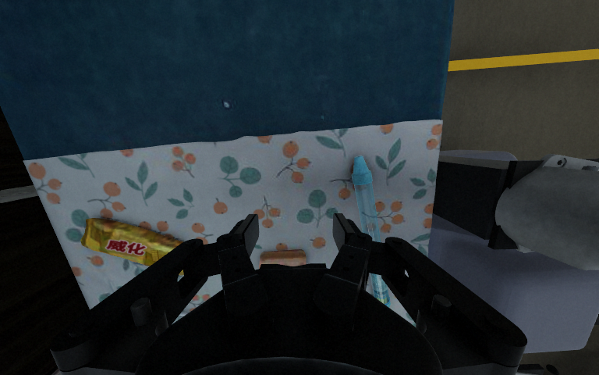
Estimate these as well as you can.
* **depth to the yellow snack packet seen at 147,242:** 31.5 centimeters.
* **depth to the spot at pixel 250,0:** 25.2 centimeters.
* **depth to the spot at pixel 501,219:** 32.4 centimeters.
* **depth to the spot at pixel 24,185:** 57.6 centimeters.
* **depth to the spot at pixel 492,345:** 5.0 centimeters.
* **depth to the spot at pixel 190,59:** 26.9 centimeters.
